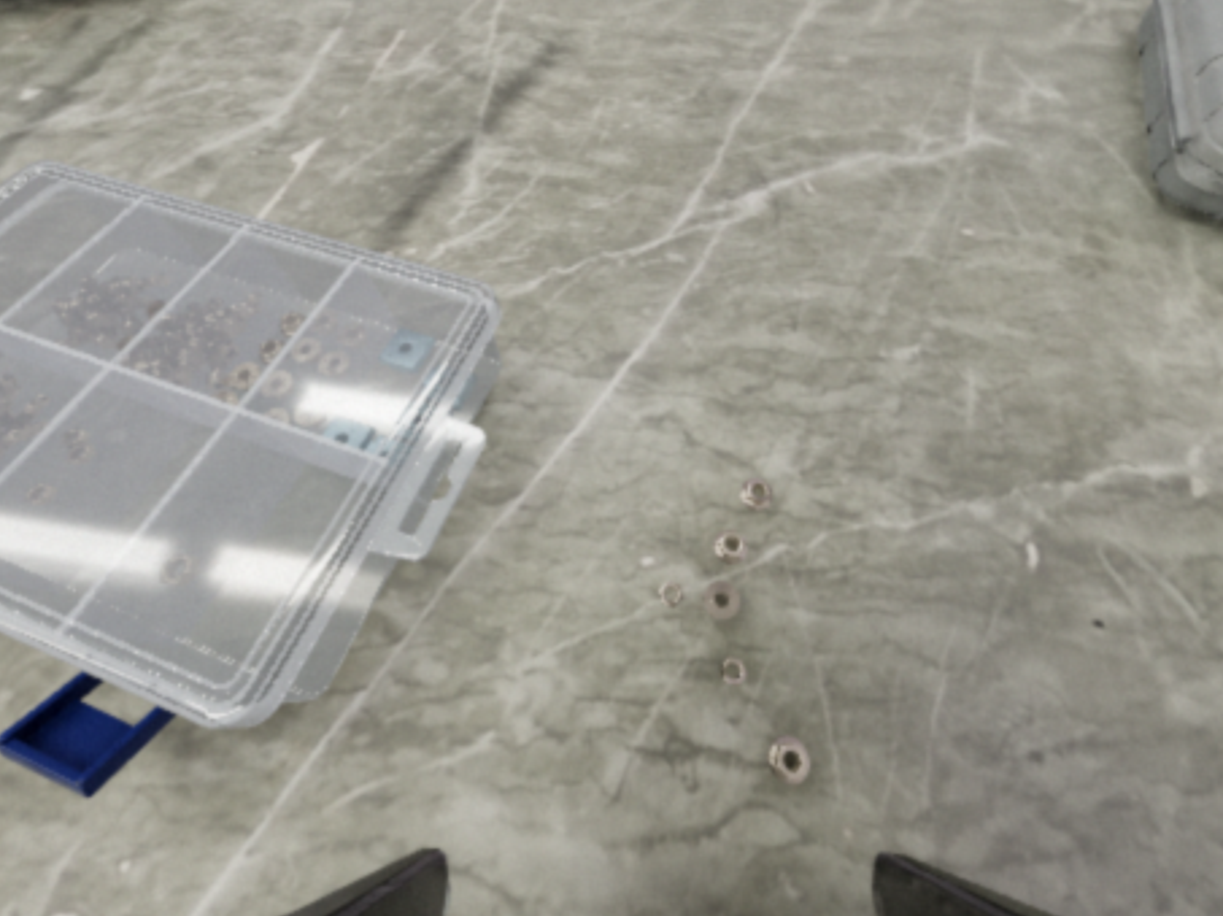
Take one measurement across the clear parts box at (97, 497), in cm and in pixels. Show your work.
Physical size: about 17.5 cm
Edge pixels: (22, 766), (182, 197)
Size in pixels = sqrt((182 - 22)^2 + (766 - 197)^2) = 591 px
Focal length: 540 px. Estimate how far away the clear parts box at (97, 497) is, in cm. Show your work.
Distance = focal length * physical size / size in pixels = 540 * 17.5 / 591 = 16.0 cm
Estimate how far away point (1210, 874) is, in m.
0.141
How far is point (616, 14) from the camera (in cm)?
35.4
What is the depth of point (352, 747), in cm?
15.3
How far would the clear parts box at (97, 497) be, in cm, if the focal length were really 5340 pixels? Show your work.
Distance = focal length * physical size / size in pixels = 5340 * 17.5 / 591 = 158.1 cm
